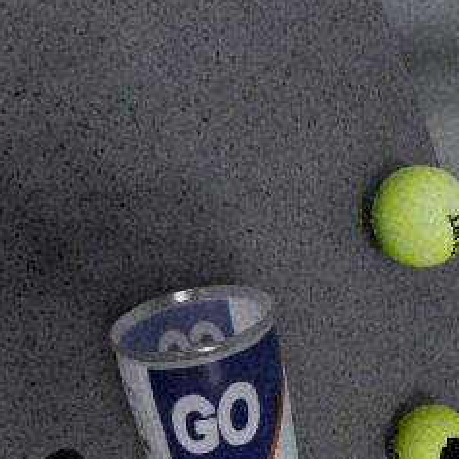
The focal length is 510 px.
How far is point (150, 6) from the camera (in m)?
0.212
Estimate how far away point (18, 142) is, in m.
0.189
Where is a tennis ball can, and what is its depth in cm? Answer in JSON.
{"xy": [210, 427], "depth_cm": 19.9}
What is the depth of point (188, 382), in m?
0.192
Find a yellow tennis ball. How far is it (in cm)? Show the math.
Pixel: (427, 217)
Edges: (405, 168), (437, 264)
Apparent size = √((437 - 405)² + (264 - 168)²) = 101 px
Real size ≈ 6.3 cm
Depth = focal length × real size / apparent size = 510 × 6.3 / 101 = 31.8 cm
